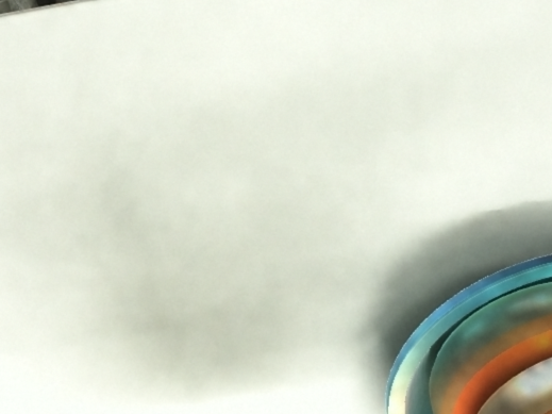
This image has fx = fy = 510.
Query: Which sits further from the lens, the spot at pixel x=308, y=27 or the spot at pixel x=263, y=403?
A) the spot at pixel x=263, y=403 B) the spot at pixel x=308, y=27
Result: A)
Query: Compare the depth of the spot at pixel x=374, y=358 and the spot at pixel x=184, y=14. Which is farther?
A) the spot at pixel x=184, y=14 B) the spot at pixel x=374, y=358
Result: B)
Query: Find the distance between the spot at pixel x=340, y=293 and the camera.
A) 155 mm B) 82 mm
Result: A)
Query: What's the range from the camera to the spot at pixel x=297, y=214?
A) 140 mm B) 221 mm
Result: A)
Query: From the camera, how far is the spot at pixel x=323, y=195?
A) 269 mm B) 524 mm C) 138 mm
Result: C)
